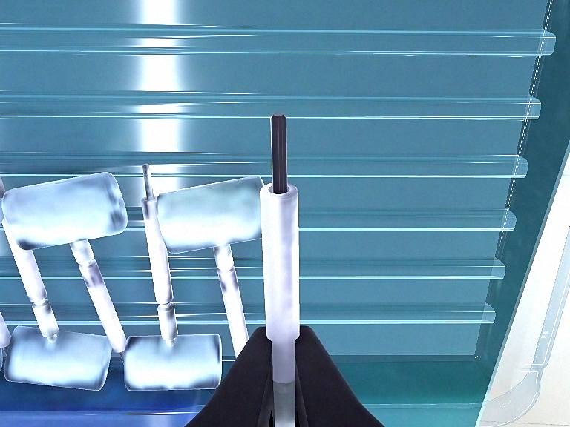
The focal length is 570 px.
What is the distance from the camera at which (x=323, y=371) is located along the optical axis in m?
0.085

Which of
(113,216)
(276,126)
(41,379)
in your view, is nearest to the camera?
(276,126)

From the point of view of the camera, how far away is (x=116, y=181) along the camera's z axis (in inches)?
7.09

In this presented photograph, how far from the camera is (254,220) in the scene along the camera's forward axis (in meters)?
0.176

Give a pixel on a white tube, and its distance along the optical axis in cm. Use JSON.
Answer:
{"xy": [280, 328], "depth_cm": 9.7}

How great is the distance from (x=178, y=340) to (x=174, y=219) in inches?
2.10

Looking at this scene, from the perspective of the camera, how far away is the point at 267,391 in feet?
0.280

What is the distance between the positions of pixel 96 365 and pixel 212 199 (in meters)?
0.079

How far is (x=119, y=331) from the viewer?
203 millimetres

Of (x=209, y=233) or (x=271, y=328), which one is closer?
(x=271, y=328)

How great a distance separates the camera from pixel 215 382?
203 mm

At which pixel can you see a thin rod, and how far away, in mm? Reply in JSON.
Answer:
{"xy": [279, 125], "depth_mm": 81}

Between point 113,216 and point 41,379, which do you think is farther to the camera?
point 41,379

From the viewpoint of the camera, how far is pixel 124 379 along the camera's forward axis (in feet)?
0.667

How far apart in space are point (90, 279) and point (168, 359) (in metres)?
0.040

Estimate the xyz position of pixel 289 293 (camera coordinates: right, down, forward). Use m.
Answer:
(0.001, 0.013, 0.094)

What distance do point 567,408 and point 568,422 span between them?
4.5 centimetres

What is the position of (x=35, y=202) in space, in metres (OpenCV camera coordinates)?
(-0.076, -0.003, 0.172)

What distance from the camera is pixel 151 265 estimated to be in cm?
19.1
